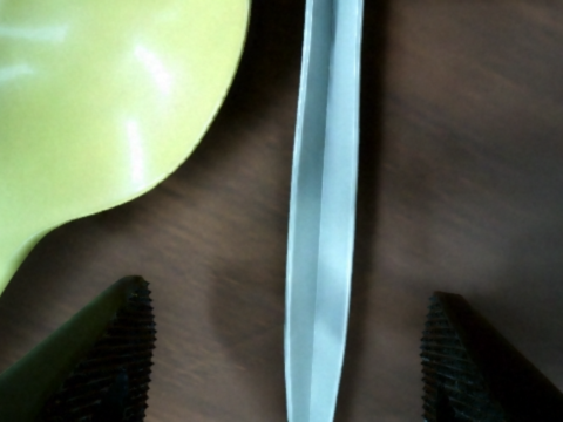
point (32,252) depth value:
11.1 centimetres.
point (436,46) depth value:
9.0 centimetres.
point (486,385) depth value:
6.7 centimetres.
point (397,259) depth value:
10.8 centimetres.
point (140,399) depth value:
9.2 centimetres.
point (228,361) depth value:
12.1 centimetres.
